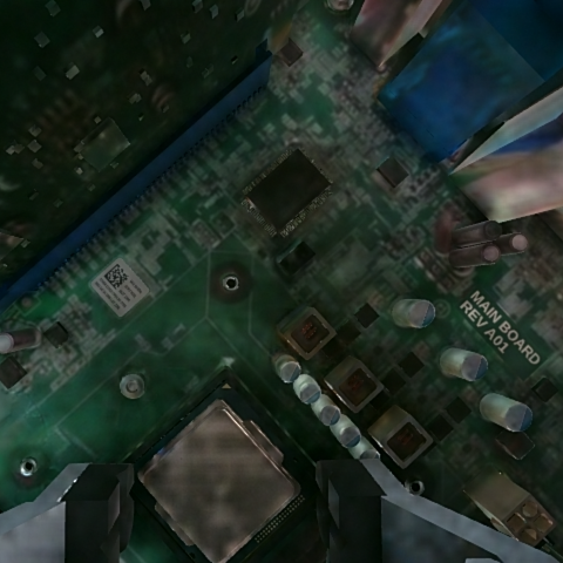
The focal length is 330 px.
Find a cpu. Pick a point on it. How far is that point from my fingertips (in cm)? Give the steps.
Where the fingertips would meet: pixel (225, 487), depth ≈ 8.3 cm
Cpu: pixel (208, 466), depth ≈ 8.4 cm
Forward = object depth − fingertip depth = 8.4 − 8.3 = 0.1 cm
Right of the fingertips ≈ -0.4 cm
Down from the fingertips ≈ -0.5 cm
Total distance = √(forward² + right² + down²) = √(0.1² + (-0.4)² + (-0.5)²) = 0.6 cm
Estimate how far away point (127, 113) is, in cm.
6.5
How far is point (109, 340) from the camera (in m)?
0.092
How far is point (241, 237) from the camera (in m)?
0.093
